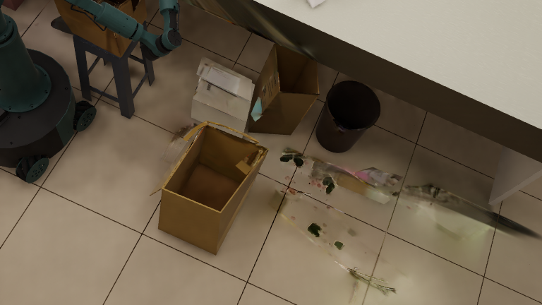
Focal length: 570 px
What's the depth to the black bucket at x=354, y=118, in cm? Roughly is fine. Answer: 287cm
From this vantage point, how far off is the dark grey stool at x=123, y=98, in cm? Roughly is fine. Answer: 259cm
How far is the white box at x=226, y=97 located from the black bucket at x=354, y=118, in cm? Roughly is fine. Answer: 67cm
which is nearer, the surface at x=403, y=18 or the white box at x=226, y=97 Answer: The surface at x=403, y=18
